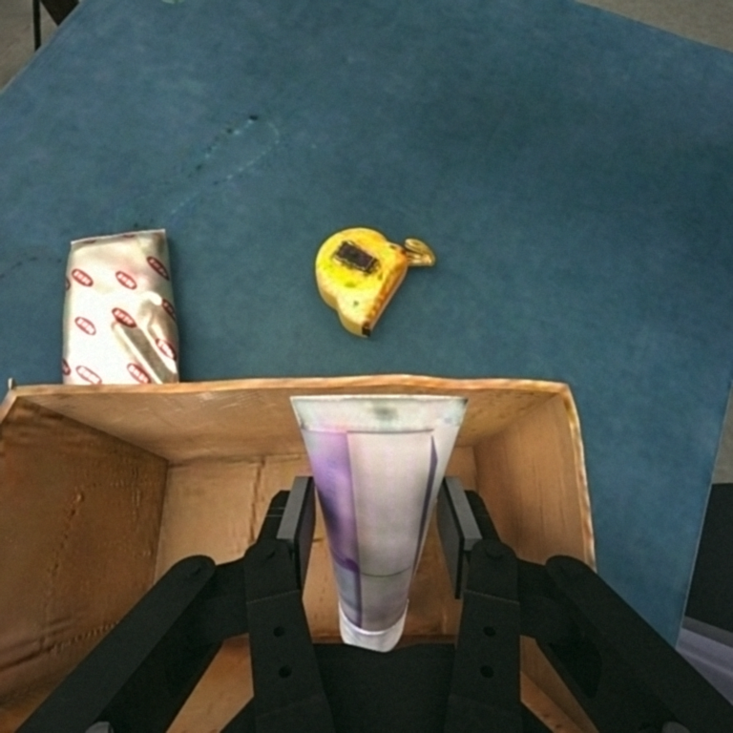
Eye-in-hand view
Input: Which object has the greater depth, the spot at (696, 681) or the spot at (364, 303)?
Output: the spot at (364, 303)
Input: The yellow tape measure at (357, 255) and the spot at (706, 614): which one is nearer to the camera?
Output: the yellow tape measure at (357, 255)
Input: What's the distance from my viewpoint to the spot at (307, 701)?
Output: 8 cm
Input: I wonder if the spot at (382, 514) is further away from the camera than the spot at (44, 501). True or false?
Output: false
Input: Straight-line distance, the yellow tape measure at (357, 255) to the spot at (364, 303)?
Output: 4 cm
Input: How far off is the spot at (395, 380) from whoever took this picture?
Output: 18 cm
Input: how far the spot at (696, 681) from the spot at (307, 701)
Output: 7 cm
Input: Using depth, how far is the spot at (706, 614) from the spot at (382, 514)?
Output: 44 cm
